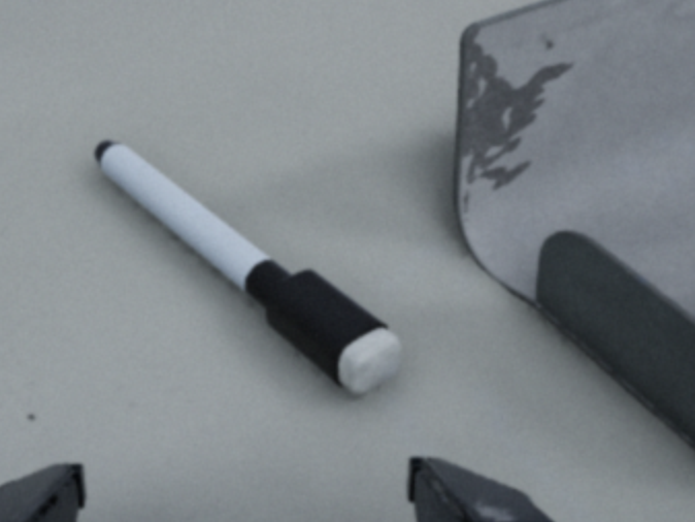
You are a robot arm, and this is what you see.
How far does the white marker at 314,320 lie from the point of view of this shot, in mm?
Somewhere near 191 mm.
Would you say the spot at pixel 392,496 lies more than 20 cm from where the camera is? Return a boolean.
False
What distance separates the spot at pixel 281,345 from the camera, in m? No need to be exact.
Close to 0.20 m.
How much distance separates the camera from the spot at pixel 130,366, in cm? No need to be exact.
About 20 cm from the camera.
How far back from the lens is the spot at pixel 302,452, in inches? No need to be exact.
The camera is 7 in from the spot at pixel 302,452.
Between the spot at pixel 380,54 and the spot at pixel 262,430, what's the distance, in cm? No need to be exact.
Just about 16 cm.
